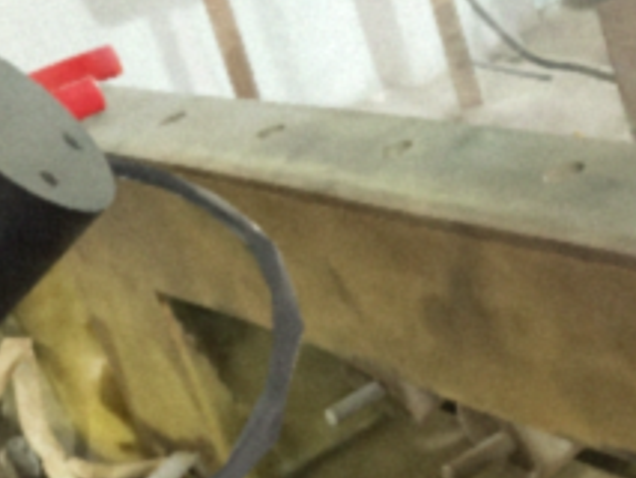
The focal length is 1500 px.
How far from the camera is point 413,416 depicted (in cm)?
61.2

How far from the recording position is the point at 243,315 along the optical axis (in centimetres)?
54.7

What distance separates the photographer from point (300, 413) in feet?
2.164

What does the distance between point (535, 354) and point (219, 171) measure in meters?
0.156

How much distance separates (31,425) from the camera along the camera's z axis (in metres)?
0.639

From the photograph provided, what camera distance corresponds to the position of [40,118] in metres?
0.353

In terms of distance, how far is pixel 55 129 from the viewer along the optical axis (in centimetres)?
35.4

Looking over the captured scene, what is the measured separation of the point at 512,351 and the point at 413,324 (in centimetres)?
4.6

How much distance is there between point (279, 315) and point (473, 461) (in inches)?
8.63

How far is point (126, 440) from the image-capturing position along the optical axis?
29.22 inches

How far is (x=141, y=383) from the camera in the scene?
27.43 inches

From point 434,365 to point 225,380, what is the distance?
21.5 centimetres

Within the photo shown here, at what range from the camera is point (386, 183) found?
43.5 centimetres

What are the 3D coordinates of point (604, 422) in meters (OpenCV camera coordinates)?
(0.072, 0.046, 0.375)

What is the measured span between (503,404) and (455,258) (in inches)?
1.79

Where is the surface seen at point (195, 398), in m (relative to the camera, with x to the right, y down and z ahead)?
(-0.051, 0.067, 0.635)

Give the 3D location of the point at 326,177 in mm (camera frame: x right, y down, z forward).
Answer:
(3, -19, 459)
